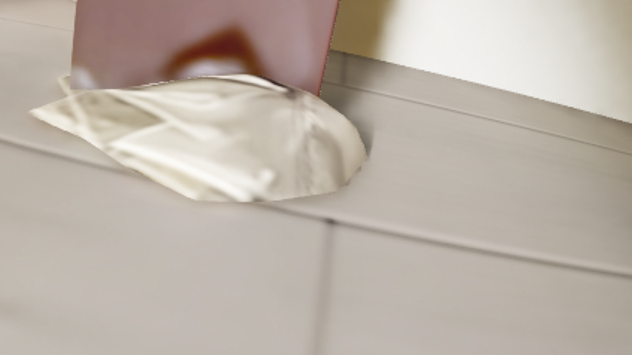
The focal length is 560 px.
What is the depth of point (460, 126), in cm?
29.4
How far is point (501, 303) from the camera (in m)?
0.149
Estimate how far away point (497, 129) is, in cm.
30.3
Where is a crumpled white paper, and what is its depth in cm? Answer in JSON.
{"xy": [156, 138], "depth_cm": 18.9}
